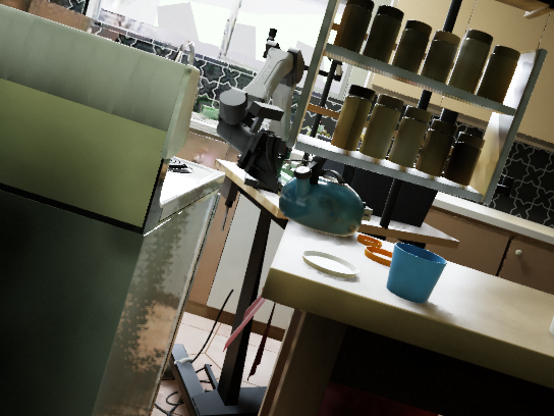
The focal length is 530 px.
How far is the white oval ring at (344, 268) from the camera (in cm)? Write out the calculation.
Physical span ≈ 9.8 cm
Edges: (302, 255), (357, 273)
Apparent span = √((357 - 302)² + (273 - 255)²) = 58 px
Depth = focal length × physical span / apparent span = 530 × 9.8 / 58 = 89.6 cm
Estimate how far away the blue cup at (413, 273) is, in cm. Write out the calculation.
Physical span ≈ 8.1 cm
Edges: (390, 266), (437, 282)
Apparent span = √((437 - 390)² + (282 - 266)²) = 50 px
Depth = focal length × physical span / apparent span = 530 × 8.1 / 50 = 85.9 cm
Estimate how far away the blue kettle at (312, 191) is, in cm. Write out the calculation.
Physical span ≈ 18.4 cm
Edges: (285, 184), (363, 206)
Apparent span = √((363 - 285)² + (206 - 184)²) = 81 px
Depth = focal length × physical span / apparent span = 530 × 18.4 / 81 = 120.4 cm
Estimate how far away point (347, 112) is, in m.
0.768
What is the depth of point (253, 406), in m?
1.803
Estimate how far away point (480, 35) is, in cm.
75.5
